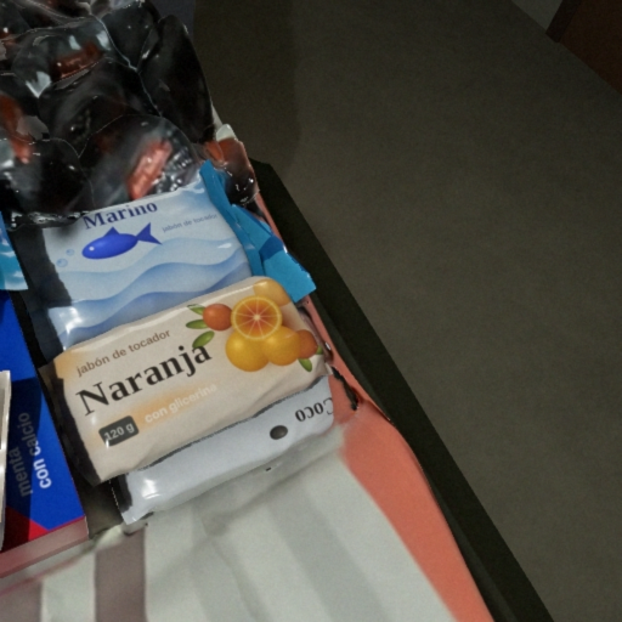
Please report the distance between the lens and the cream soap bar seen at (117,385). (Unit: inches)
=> 9.3 in.
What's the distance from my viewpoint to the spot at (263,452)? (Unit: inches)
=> 10.5 in.
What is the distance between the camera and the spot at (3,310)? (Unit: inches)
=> 8.8 in.
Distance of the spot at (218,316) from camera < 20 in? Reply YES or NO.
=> YES.
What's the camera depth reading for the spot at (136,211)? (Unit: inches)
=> 11.4 in.
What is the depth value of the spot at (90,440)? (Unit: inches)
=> 8.9 in.
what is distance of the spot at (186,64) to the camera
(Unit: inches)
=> 14.0 in.
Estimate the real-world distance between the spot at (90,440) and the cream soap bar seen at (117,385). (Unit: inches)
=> 0.9 in.
